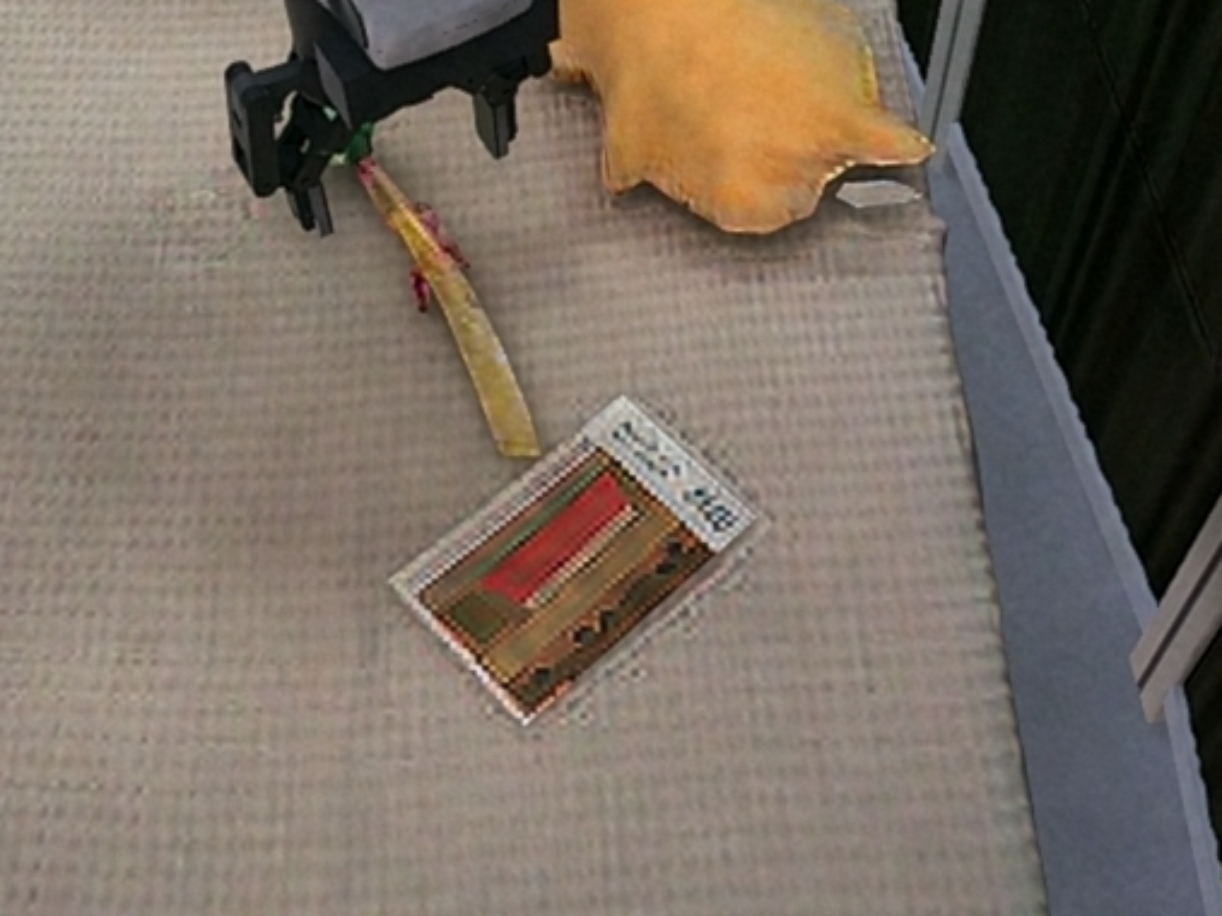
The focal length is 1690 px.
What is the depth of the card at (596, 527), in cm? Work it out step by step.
Actual span ~ 13.8 cm
Endpoints: (453, 655), (683, 451)
Span in pixels = sqrt((683 - 453)**2 + (655 - 451)**2) = 307 px
Depth = focal length * actual span / span in pixels = 1690 * 13.8 / 307 = 76.0 cm
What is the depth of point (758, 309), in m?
0.80
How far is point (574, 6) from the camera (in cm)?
85.1
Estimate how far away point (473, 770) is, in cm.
68.1
